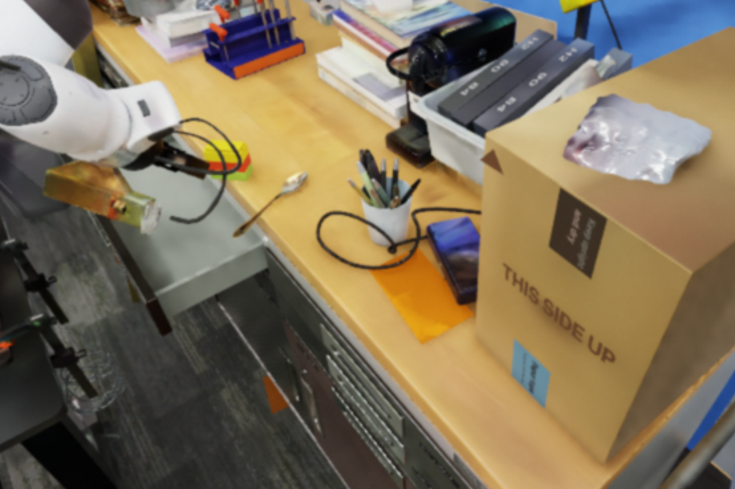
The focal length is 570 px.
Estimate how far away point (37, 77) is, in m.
0.545
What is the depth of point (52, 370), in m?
0.925
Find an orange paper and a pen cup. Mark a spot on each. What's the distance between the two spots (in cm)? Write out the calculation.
Orange paper: at (419, 302), depth ≈ 77.6 cm
Pen cup: at (393, 227), depth ≈ 82.6 cm
Gap in the image plane ≈ 11.0 cm
Depth gap = 82.6 - 77.6 = 5.0 cm
Straight-line distance = sqrt(gap in the image plane^2 + depth gap^2) = sqrt(11.0^2 + 5.0^2) = 12.1 cm
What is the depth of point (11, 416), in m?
0.863
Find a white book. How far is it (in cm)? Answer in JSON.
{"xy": [382, 89], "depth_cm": 109.5}
